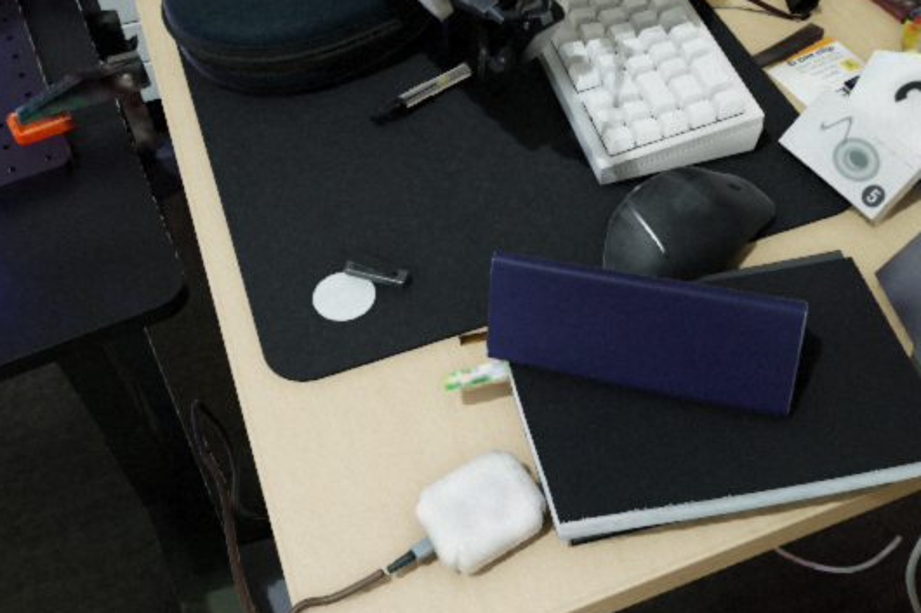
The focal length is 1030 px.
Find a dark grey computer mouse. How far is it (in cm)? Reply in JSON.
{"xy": [722, 209], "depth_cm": 62.5}
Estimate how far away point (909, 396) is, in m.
0.551
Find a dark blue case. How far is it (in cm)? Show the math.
Pixel: (645, 322)
Endpoints: (488, 308), (799, 360)
Size in the image = sqrt((799 - 488)^2 + (360 - 308)^2) = 315 px
Physical size: about 16.4 cm
Depth = focal length * physical size / size in the image = 1030 * 16.4 / 315 = 53.6 cm
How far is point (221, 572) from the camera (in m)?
1.230
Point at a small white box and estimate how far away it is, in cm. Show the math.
Pixel: (852, 134)
Endpoints: (804, 111), (903, 195)
Size in the image = sqrt((903 - 804)^2 + (195 - 111)^2) = 130 px
Physical size: about 8.8 cm
Depth = focal length * physical size / size in the image = 1030 * 8.8 / 130 = 69.7 cm
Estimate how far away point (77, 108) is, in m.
0.757
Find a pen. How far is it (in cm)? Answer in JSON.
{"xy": [461, 72], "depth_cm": 74.9}
